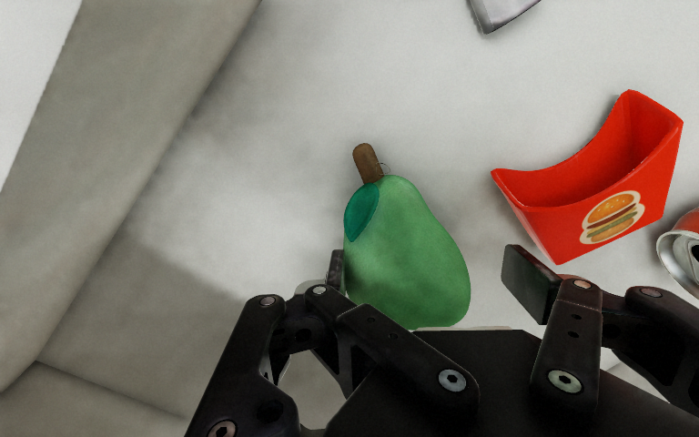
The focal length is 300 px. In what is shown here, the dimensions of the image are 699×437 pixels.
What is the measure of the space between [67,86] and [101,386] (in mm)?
268

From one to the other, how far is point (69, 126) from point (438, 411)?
11.0 centimetres

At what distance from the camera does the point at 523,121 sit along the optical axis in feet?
0.523

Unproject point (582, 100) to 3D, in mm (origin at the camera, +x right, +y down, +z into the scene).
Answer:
(122, -62, 156)

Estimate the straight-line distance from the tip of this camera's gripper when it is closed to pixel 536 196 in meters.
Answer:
0.078

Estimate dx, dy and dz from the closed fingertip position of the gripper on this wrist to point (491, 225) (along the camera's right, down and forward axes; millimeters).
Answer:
(50, -16, 19)

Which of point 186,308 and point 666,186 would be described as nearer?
point 666,186

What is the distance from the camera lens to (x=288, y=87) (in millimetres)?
147

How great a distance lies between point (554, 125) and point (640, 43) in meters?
0.049

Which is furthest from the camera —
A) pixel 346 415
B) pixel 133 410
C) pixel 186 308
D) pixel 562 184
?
pixel 133 410

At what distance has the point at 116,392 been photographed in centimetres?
23.7

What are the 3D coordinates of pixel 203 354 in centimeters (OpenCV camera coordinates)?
(-11.0, 10.2, 22.4)

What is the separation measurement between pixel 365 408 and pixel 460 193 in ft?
0.450

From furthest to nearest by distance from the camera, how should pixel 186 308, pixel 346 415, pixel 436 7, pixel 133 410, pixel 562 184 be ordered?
1. pixel 133 410
2. pixel 186 308
3. pixel 562 184
4. pixel 436 7
5. pixel 346 415

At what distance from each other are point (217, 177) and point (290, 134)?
1.87 inches

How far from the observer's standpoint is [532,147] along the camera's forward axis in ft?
0.544

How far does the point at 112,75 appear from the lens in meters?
0.075

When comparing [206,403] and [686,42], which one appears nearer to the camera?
[206,403]

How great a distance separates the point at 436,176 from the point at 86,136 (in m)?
0.151

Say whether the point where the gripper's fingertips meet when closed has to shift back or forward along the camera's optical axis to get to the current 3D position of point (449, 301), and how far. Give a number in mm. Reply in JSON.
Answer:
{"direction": "back", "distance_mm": 36}

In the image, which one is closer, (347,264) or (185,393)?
(347,264)

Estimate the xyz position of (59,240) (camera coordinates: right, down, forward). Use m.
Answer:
(-0.111, 0.009, 0.115)

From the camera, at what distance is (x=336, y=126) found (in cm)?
15.6

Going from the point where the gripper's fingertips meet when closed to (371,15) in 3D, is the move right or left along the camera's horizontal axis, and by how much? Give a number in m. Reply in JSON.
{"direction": "left", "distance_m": 0.029}

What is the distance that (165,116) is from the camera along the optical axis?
0.405 feet

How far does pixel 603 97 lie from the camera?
0.512 ft

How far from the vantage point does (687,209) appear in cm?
18.9
